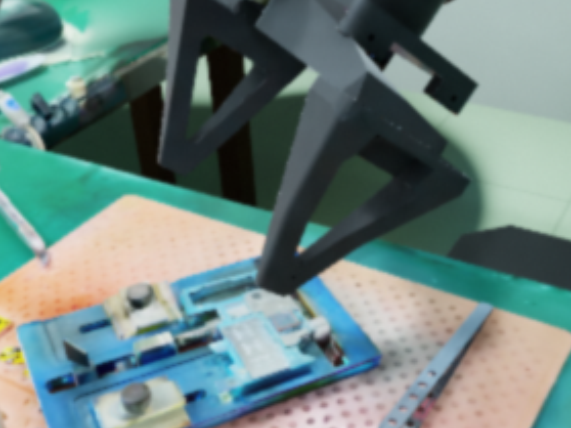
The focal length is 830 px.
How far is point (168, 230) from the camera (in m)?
0.430
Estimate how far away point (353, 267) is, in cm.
40.3
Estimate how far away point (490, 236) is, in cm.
130.9
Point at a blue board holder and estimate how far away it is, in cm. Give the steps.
Location: (195, 314)
Opposite edges: (39, 404), (335, 297)
Size in the image = √((335 - 39)² + (404 - 297)²) = 315 px
Actual size ≈ 13.0 cm
Depth = focal length · actual size / size in the image = 830 · 13.0 / 315 = 34.3 cm
